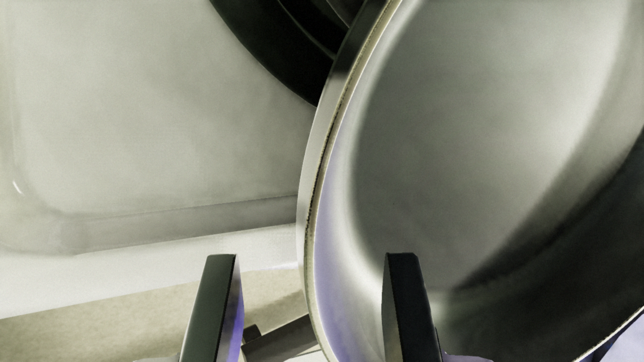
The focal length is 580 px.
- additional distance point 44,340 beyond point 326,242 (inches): 43
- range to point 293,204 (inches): 7
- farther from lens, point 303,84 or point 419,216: point 419,216
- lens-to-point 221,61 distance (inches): 6
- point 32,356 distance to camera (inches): 50
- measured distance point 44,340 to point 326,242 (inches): 51
